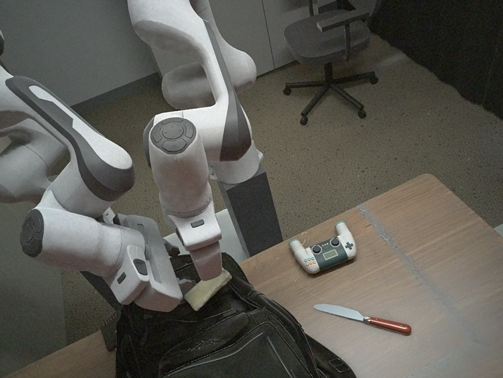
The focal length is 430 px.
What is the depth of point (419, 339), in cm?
92.1
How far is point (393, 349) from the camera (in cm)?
91.8
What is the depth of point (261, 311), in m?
0.889
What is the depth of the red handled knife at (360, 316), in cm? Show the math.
True span ≈ 21.4 cm
Edges: (316, 304), (411, 330)
Span in the image = √((411 − 316)² + (330 − 304)²) = 98 px
Depth = focal length × true span ÷ span in the image = 430 × 21.4 ÷ 98 = 93.9 cm
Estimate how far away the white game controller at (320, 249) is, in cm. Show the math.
True span ≈ 15.2 cm
Edges: (296, 259), (353, 237)
Span in the image = √((353 − 296)² + (259 − 237)²) = 61 px
Depth = focal length × true span ÷ span in the image = 430 × 15.2 ÷ 61 = 107.1 cm
